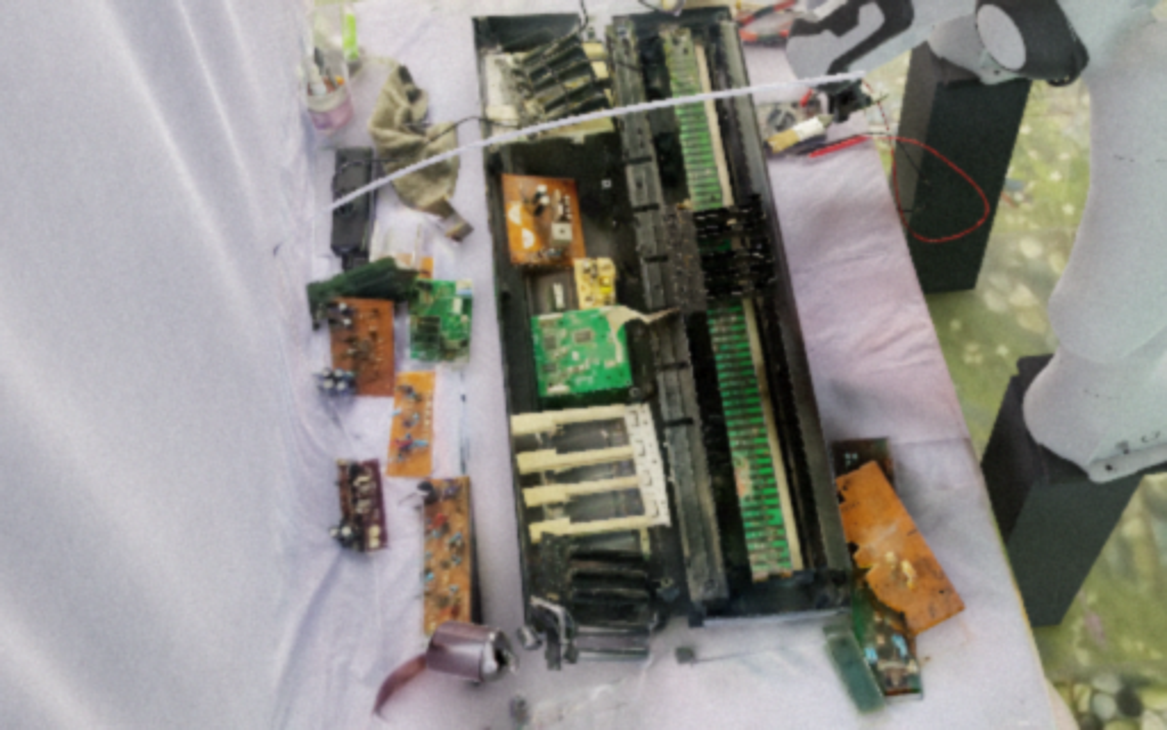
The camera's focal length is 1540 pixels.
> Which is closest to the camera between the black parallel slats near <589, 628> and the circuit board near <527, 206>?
black parallel slats
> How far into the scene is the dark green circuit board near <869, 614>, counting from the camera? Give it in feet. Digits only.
5.9
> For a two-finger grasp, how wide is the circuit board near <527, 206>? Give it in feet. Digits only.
0.3
